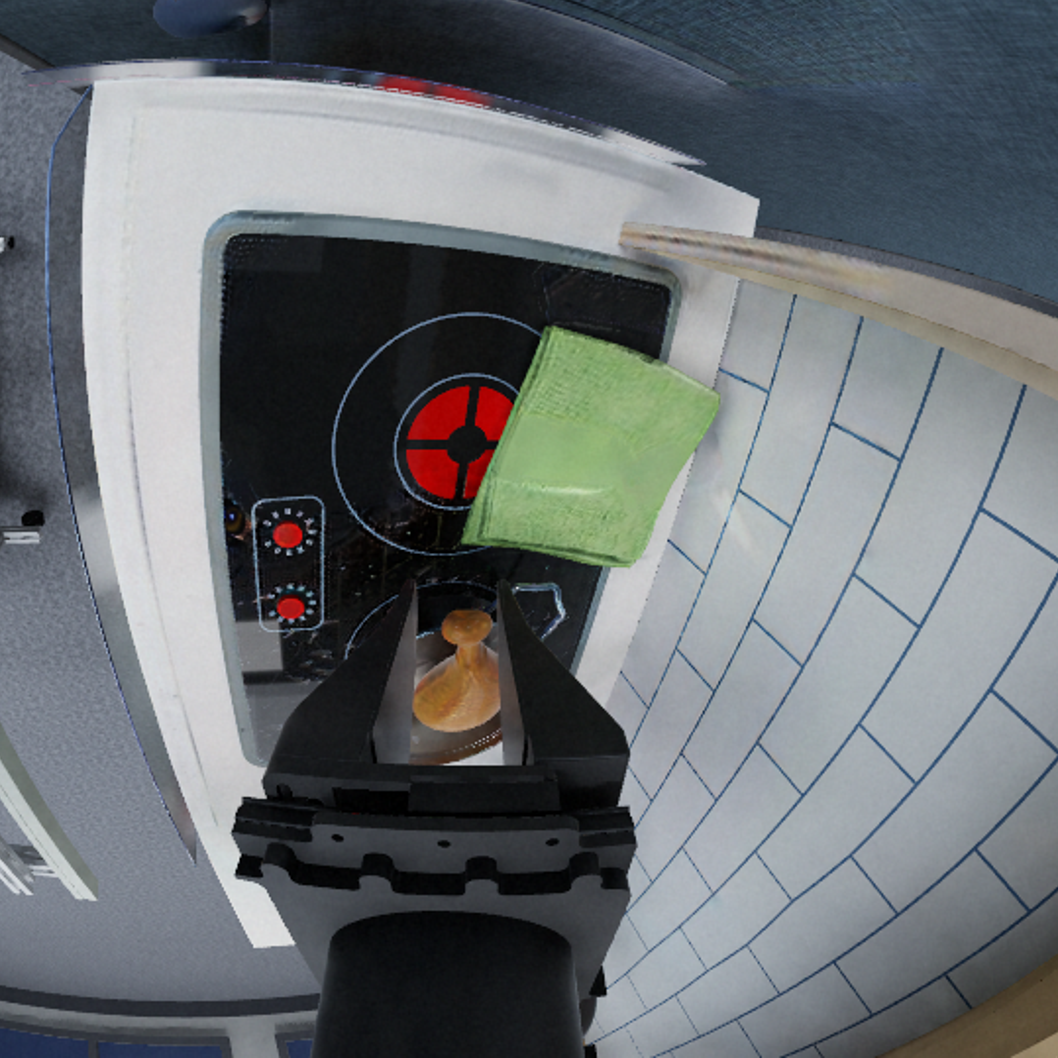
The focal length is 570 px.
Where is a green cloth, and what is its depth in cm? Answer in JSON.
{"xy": [556, 448], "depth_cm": 23.7}
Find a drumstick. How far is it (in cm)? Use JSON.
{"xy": [438, 693], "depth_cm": 24.9}
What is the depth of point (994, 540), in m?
0.133
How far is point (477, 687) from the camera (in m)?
0.238
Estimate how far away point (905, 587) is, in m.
0.167
